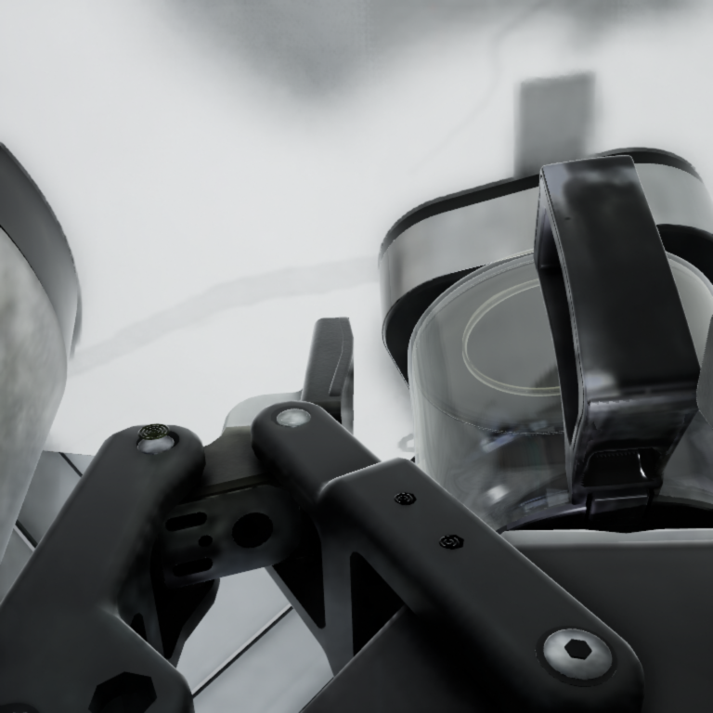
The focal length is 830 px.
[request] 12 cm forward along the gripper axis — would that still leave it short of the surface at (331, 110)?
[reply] yes
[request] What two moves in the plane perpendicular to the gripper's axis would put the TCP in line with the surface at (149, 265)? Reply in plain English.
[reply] It's 13.0 cm left and 5.6 cm down.
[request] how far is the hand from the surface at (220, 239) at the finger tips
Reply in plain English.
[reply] I'd put it at 21.9 cm.
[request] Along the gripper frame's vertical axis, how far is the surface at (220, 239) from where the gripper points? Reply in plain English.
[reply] Shift 4.2 cm down.
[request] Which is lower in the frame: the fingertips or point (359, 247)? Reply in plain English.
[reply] The fingertips are lower in the frame.
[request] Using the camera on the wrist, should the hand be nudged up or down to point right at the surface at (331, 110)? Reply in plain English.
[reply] In the picture, up.
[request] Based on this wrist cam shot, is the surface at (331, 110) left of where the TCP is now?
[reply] yes
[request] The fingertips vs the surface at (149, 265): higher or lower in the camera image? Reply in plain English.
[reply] The fingertips are lower in the camera image.
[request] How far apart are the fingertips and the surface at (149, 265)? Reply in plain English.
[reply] The gap is 24.4 cm.
